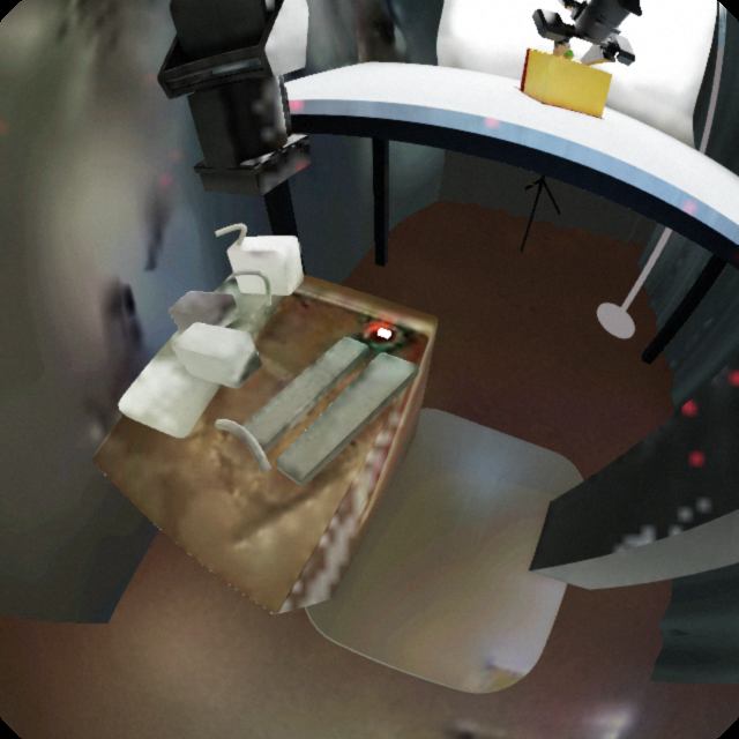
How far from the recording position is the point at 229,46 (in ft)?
0.461

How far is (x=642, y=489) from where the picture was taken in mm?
291

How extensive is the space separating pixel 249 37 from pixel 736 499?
0.456m

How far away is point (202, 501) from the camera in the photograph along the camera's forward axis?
0.931ft

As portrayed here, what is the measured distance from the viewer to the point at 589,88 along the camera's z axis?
385mm

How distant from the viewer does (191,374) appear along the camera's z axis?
33.5 cm

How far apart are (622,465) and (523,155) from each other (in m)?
0.427

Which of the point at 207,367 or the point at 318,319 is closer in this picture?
the point at 207,367

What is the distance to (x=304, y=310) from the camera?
417 mm

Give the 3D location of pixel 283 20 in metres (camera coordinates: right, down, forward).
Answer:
(-0.050, -0.203, 0.126)

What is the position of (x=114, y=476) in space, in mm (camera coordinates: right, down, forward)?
(-273, 114, 294)

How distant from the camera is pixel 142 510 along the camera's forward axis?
0.275 m

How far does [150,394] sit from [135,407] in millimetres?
22

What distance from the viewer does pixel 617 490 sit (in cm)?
34.8

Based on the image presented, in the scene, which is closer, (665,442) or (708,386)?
(708,386)

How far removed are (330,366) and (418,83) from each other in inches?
20.66

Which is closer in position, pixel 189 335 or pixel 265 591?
pixel 265 591
